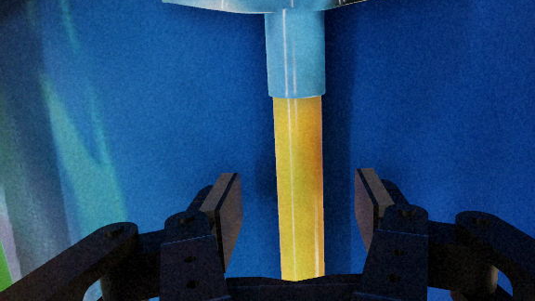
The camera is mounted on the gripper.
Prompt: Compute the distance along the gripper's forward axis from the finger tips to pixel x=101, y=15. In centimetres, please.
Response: Around 1.6 cm forward.

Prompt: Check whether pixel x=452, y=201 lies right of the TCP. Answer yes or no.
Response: yes

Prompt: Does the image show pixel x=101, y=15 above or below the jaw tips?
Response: In the image, pixel x=101, y=15 is above the jaw tips.

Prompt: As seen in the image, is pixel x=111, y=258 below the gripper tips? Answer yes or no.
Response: Yes.

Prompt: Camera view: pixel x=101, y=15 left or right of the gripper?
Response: Pixel x=101, y=15? left.

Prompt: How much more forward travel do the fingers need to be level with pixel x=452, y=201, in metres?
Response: Pixel x=452, y=201: 0.021 m.

